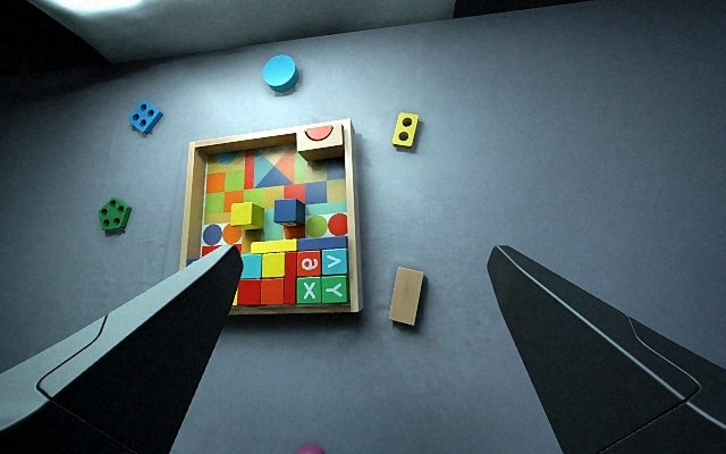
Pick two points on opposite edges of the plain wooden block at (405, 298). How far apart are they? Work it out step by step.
Physical size: about 6.0 cm
Edges: (401, 322), (411, 269)
Apparent size = sqrt((411 - 401)^2 + (322 - 269)^2) = 54 px
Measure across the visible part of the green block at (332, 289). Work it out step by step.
Physical size: about 3.1 cm
Edges: (322, 290), (350, 288)
Apparent size = sqrt((350 - 322)^2 + (290 - 288)^2) = 28 px
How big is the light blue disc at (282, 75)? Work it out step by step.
Physical size: about 5.4 cm
Edges: (271, 59), (291, 89)
Apparent size = sqrt((291 - 271)^2 + (89 - 59)^2) = 36 px
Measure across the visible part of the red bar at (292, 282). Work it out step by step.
Physical size: about 5.9 cm
Edges: (292, 303), (294, 252)
Apparent size = sqrt((294 - 292)^2 + (303 - 252)^2) = 51 px
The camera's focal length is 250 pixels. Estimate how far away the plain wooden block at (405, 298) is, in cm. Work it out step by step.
Depth = focal length * physical size / apparent size = 250 * 6.0 / 54 = 27.8 cm
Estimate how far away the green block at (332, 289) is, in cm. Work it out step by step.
Depth = focal length * physical size / apparent size = 250 * 3.1 / 28 = 27.7 cm
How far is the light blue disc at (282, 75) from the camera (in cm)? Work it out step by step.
Depth = focal length * physical size / apparent size = 250 * 5.4 / 36 = 37.5 cm
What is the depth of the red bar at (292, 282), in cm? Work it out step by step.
Depth = focal length * physical size / apparent size = 250 * 5.9 / 51 = 28.9 cm
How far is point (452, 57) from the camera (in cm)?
34.1
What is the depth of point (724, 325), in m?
0.24
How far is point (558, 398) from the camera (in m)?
0.06
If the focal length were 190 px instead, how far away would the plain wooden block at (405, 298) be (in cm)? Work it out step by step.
Depth = focal length * physical size / apparent size = 190 * 6.0 / 54 = 21.1 cm
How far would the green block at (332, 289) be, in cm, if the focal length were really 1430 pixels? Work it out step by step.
Depth = focal length * physical size / apparent size = 1430 * 3.1 / 28 = 158.3 cm
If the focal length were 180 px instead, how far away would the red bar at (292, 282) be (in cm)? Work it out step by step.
Depth = focal length * physical size / apparent size = 180 * 5.9 / 51 = 20.8 cm
